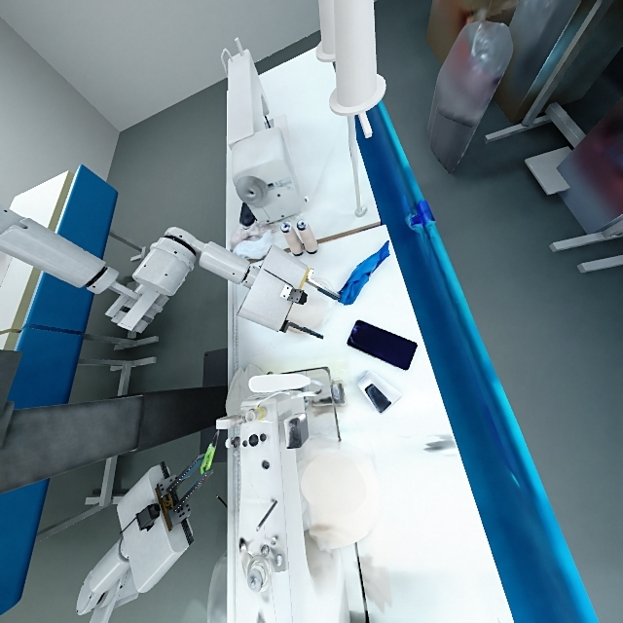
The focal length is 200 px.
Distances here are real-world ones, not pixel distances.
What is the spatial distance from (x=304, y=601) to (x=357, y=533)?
162 mm

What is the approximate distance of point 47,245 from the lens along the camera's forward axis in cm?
36.7

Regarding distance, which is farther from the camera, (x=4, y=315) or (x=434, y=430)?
(x=4, y=315)

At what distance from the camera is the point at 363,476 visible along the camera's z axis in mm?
431

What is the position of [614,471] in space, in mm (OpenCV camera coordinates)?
(1286, 679, 843)

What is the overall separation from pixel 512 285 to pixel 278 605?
1.566 metres

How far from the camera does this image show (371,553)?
1.305ft

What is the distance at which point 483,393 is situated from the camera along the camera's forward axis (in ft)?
1.510

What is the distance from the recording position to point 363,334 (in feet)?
1.684

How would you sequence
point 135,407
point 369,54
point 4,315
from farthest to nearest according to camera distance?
point 4,315 > point 135,407 > point 369,54

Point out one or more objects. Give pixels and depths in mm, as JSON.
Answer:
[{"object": "white sewing machine", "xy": [268, 471], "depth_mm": 291}, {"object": "black phone", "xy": [380, 342], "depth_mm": 497}, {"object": "blue cloth", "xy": [376, 259], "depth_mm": 550}]

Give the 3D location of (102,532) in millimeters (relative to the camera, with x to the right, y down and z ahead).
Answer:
(-1415, 1501, 1347)

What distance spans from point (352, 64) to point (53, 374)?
1640 mm

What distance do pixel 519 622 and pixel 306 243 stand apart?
3.405ft

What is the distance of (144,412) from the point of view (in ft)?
1.662

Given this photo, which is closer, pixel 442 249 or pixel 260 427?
pixel 260 427

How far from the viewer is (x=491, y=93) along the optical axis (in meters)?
1.049

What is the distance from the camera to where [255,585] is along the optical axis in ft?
0.805
